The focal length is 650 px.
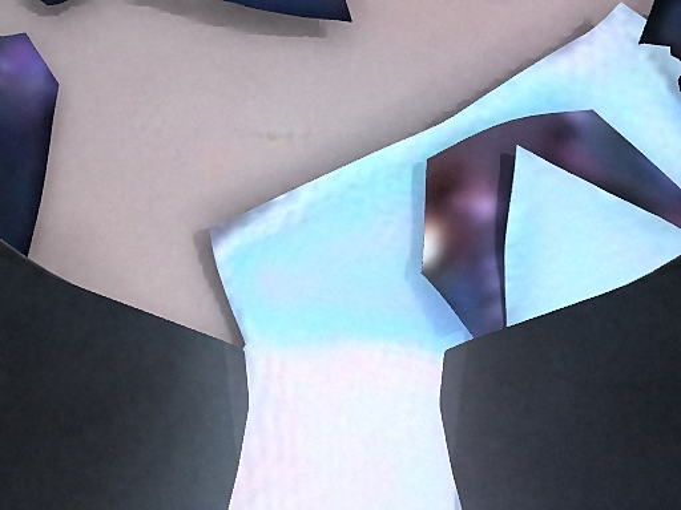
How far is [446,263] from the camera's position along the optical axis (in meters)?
0.182

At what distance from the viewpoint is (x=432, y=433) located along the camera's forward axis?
18.7 cm

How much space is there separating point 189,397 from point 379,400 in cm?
12.7

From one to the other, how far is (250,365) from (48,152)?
0.315 ft

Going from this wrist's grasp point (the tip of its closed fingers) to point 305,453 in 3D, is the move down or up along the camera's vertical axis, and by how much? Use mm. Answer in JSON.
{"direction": "down", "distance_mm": 35}

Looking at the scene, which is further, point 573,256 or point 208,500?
point 573,256

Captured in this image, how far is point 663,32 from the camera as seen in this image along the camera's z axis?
0.195m

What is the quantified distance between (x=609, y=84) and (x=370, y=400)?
0.116 meters

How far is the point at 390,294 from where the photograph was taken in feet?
0.632

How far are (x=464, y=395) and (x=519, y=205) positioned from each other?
0.101m

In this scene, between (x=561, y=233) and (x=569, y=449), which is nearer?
(x=569, y=449)

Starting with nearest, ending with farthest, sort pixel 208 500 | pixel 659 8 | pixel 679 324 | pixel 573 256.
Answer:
pixel 679 324
pixel 208 500
pixel 573 256
pixel 659 8

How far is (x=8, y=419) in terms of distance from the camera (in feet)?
0.114

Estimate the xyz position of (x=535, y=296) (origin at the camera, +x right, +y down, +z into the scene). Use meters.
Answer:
(0.053, 0.011, 0.176)

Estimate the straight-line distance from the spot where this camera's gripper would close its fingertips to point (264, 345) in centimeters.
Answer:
8.6

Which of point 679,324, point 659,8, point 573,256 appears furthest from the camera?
point 659,8

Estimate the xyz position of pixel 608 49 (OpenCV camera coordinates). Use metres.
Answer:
(0.080, -0.061, 0.194)

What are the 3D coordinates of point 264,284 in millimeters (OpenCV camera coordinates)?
(-22, 9, 191)

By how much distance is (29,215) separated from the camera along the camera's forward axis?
0.669 ft

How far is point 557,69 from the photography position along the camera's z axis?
193 millimetres

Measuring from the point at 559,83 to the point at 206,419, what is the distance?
0.516ft

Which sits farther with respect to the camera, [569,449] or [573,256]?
[573,256]

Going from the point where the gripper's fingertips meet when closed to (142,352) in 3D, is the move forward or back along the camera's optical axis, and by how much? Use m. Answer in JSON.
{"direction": "back", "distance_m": 0.051}

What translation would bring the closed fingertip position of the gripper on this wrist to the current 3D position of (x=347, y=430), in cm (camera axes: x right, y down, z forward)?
(0.2, 3.1, 7.9)

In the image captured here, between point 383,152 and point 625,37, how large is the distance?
8.1 centimetres

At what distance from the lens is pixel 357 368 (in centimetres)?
19.2

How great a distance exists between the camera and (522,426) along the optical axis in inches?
2.49
